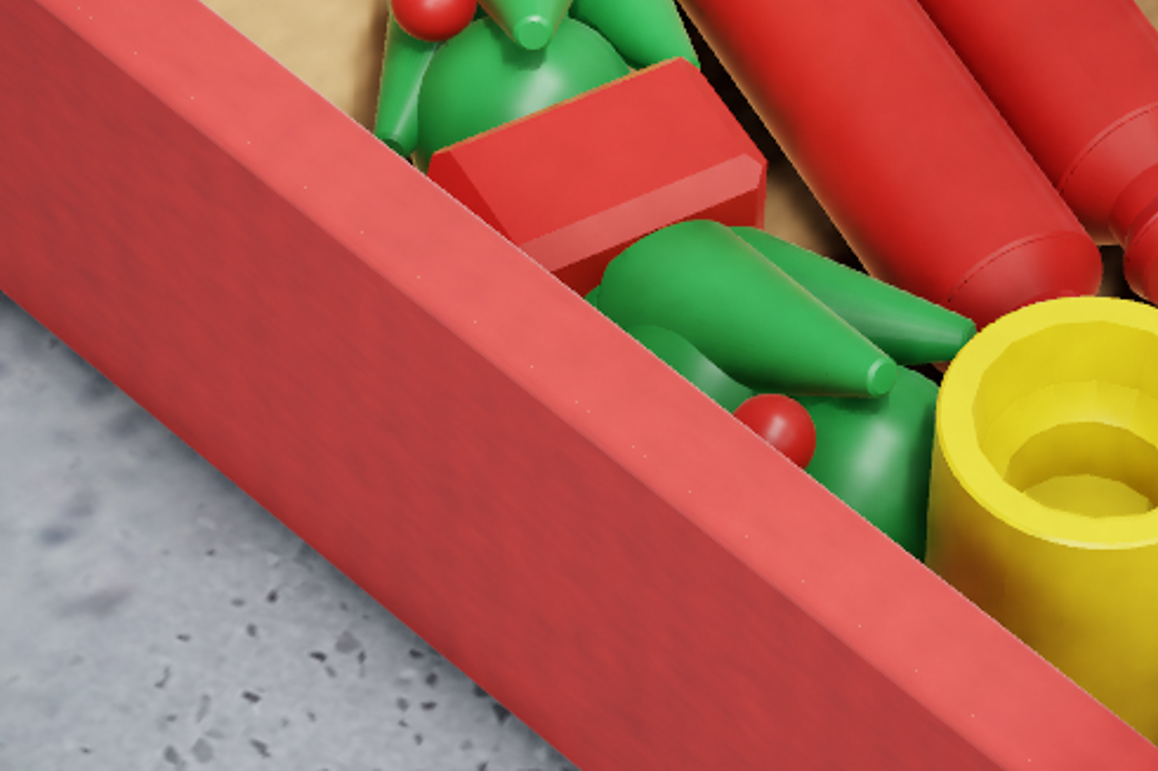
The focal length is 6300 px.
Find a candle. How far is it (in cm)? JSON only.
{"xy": [937, 178], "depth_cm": 49.7}
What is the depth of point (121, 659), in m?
0.485
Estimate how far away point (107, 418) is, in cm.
50.0
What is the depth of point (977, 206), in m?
0.494
